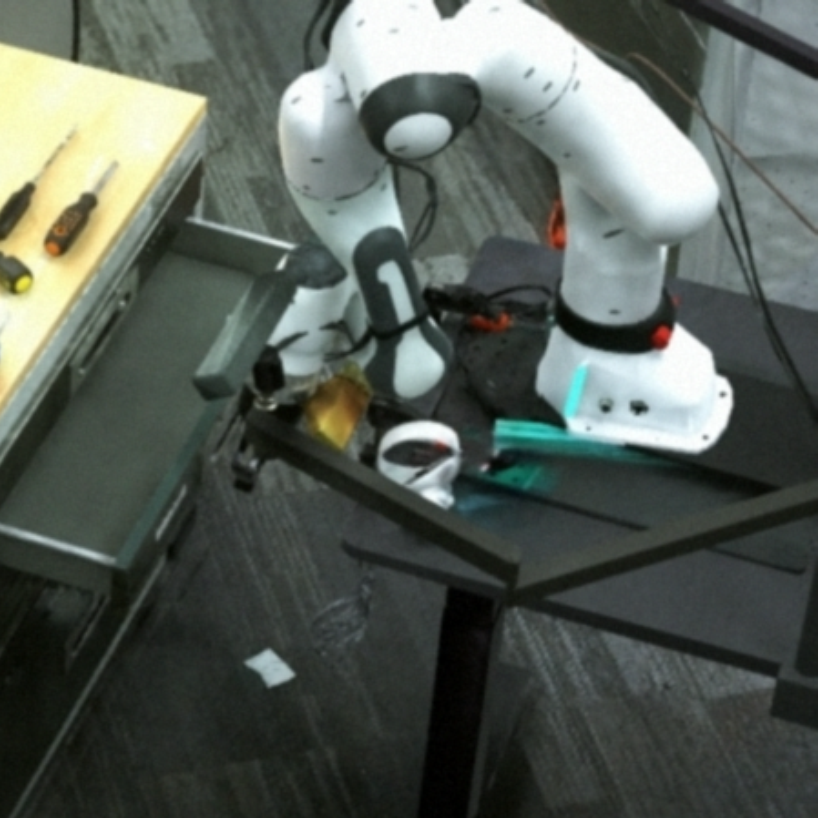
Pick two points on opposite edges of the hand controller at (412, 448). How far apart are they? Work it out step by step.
Real size: about 8.9 cm
Edges: (386, 435), (457, 473)
Apparent size = sqrt((457 - 386)^2 + (473 - 435)^2) = 81 px
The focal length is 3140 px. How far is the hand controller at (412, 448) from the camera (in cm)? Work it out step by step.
Distance = focal length * real size / apparent size = 3140 * 8.9 / 81 = 345.0 cm
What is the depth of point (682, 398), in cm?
347.8
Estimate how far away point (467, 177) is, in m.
5.222
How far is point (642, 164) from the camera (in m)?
3.248
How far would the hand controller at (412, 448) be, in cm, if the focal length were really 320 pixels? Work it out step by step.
Distance = focal length * real size / apparent size = 320 * 8.9 / 81 = 35.2 cm
